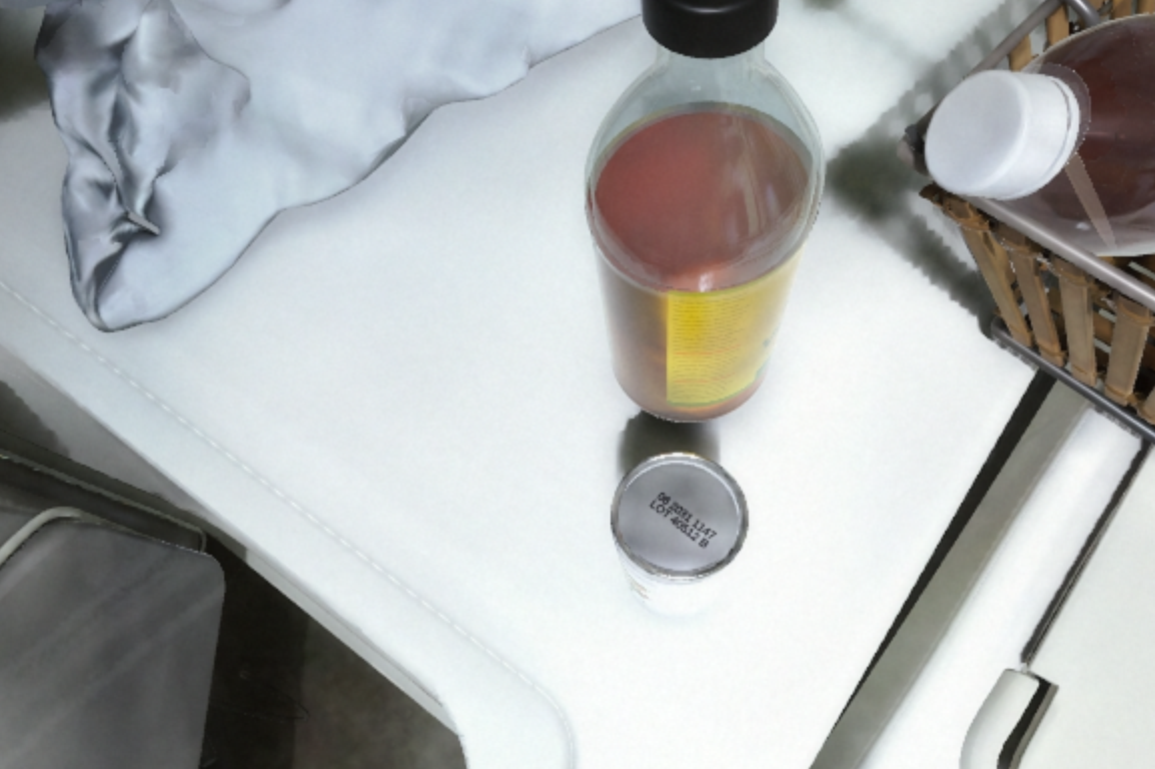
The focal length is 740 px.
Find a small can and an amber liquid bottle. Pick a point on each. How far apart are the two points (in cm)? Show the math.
Small can: pixel (681, 557), depth ≈ 22.1 cm
Amber liquid bottle: pixel (709, 287), depth ≈ 21.4 cm
Offset in the image plane ≈ 8.0 cm
Depth offset = 22.1 - 21.4 = 0.7 cm
Total distance = √(offset in the image plane² + depth offset²) = √(8.0² + 0.7²) = 8.0 cm
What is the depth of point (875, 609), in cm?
28.3
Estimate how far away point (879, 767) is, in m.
0.267
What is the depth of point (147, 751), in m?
0.667
